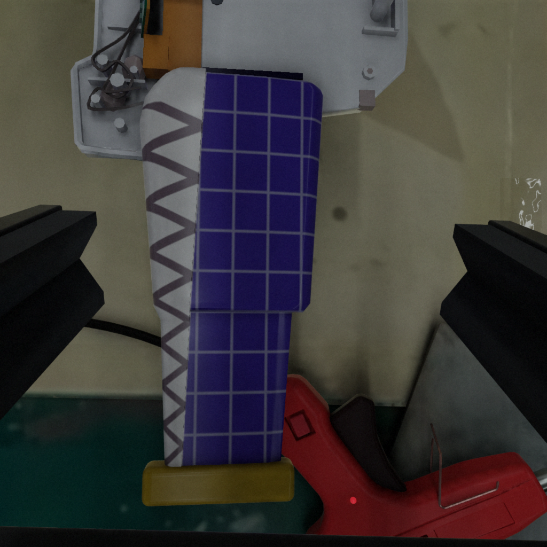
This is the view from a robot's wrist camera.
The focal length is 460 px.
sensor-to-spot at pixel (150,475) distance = 0.119 m
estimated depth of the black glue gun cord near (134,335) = 0.245 m
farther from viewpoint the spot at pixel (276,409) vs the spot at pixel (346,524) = the spot at pixel (346,524)
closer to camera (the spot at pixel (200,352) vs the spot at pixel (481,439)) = the spot at pixel (200,352)
